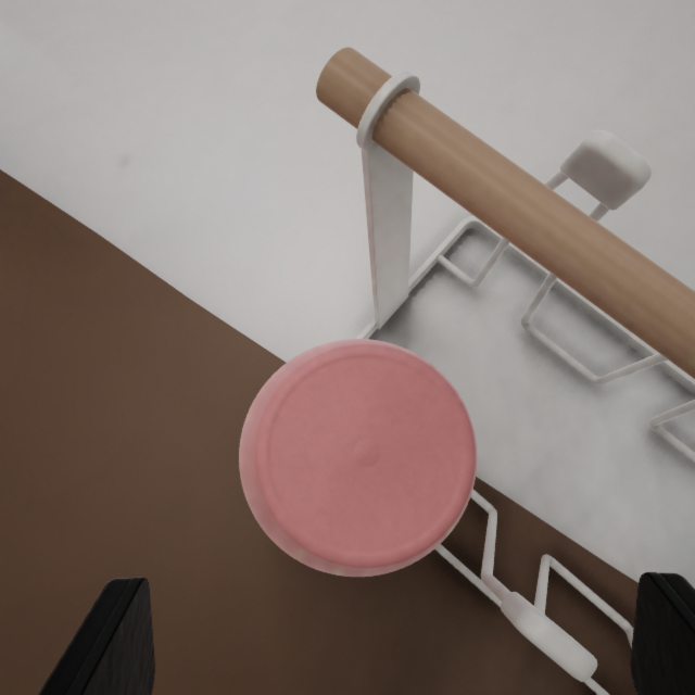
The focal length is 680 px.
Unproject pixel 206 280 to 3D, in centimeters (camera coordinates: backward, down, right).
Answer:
(-34.5, -3.4, -7.1)

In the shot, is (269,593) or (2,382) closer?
(269,593)

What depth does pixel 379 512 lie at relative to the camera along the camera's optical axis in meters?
0.160

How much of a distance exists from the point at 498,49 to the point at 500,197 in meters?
0.258

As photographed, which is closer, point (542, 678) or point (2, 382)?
point (542, 678)

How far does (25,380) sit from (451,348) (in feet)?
0.688

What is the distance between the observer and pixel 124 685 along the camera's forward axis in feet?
0.332

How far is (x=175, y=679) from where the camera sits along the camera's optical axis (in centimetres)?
29.8

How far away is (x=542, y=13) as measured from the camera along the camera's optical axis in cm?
37.3

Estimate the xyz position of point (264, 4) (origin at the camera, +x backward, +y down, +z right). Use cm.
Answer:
(-38.3, -19.3, -4.7)

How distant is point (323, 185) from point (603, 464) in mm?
195

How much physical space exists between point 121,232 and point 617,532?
11.13 inches

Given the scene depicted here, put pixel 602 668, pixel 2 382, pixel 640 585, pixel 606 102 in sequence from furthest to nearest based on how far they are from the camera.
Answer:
pixel 606 102 > pixel 2 382 > pixel 602 668 > pixel 640 585

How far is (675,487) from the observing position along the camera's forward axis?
309 millimetres

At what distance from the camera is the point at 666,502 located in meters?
0.308

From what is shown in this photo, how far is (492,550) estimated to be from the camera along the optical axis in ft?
0.792

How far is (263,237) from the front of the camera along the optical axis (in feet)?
1.145
